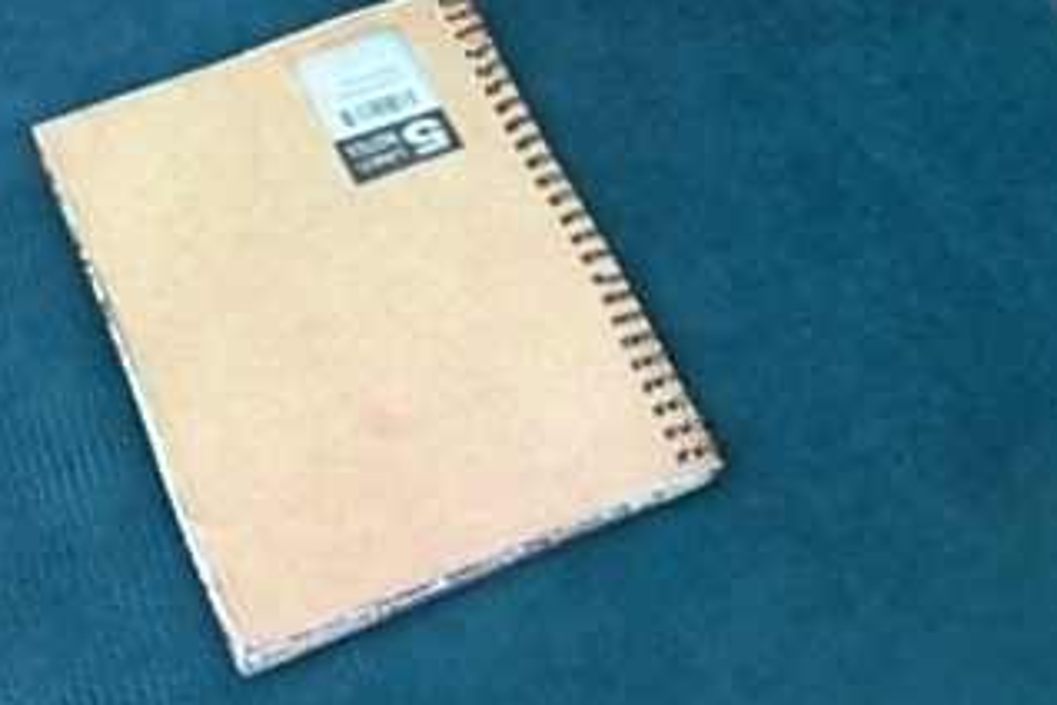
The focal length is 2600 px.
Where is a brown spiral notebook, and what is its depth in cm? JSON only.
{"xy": [383, 377], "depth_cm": 77.5}
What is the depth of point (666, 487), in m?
0.738
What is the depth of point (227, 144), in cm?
83.7
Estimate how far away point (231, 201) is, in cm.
82.3
